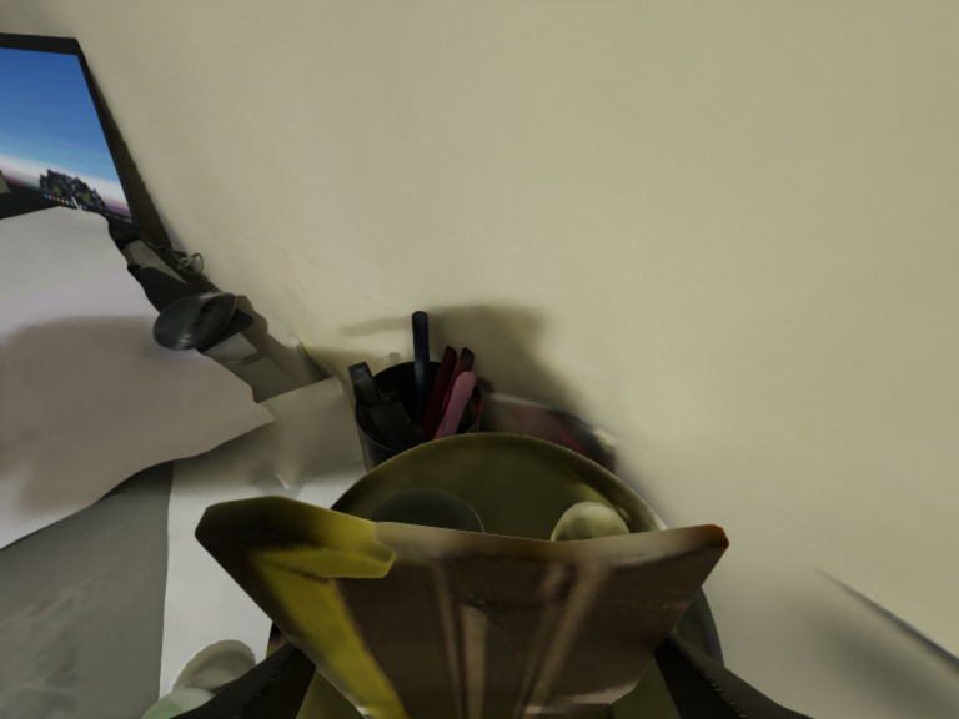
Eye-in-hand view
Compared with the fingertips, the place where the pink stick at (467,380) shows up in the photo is higher.
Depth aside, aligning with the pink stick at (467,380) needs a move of 0.8 cm left and 4.7 cm up.
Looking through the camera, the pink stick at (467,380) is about 23.6 cm away.
